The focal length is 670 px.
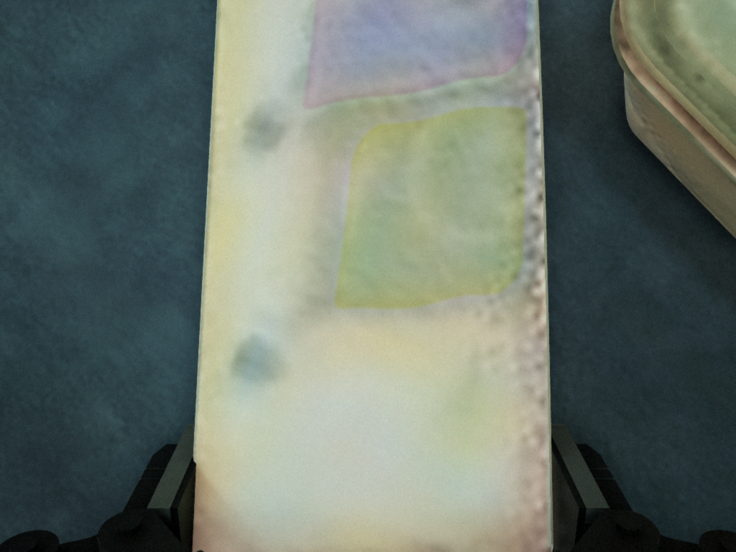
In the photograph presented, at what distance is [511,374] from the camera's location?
0.160 m

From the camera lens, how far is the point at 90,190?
208 millimetres

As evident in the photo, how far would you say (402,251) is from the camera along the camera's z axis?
163mm

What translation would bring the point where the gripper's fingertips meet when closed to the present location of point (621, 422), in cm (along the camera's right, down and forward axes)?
(7.3, -0.3, 1.2)

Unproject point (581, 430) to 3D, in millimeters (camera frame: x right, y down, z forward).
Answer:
(63, 46, 198)

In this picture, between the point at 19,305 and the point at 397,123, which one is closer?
the point at 397,123

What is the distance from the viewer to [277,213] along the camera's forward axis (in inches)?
6.43

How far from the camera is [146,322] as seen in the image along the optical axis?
20.3 cm

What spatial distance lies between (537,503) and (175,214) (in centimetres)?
13.3

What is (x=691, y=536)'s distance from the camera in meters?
0.194

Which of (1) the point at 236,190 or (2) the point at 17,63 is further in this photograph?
(2) the point at 17,63

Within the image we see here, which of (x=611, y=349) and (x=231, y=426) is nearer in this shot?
(x=231, y=426)

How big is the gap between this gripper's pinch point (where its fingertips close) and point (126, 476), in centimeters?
7.5

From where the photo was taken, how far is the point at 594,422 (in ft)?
0.651

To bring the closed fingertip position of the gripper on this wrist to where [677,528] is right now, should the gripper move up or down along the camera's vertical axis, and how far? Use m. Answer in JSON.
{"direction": "down", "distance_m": 0.027}

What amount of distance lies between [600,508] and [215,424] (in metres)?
0.088

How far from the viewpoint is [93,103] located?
0.695 feet

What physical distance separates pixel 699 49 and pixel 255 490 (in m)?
0.147

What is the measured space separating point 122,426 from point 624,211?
166 mm

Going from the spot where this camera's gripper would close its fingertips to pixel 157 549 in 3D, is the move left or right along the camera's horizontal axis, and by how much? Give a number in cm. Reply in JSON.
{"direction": "left", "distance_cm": 4.3}

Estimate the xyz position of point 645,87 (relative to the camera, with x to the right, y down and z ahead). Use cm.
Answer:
(6.8, -4.6, 16.3)

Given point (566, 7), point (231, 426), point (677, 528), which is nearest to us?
point (231, 426)

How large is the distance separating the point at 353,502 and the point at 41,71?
16.6cm

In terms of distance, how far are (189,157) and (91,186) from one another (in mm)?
32

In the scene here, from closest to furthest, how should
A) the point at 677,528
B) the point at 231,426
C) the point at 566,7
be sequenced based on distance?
the point at 231,426 < the point at 677,528 < the point at 566,7

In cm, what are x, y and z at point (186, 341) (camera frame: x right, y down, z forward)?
(-5.5, 2.0, 20.2)

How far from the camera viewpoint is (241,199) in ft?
0.542
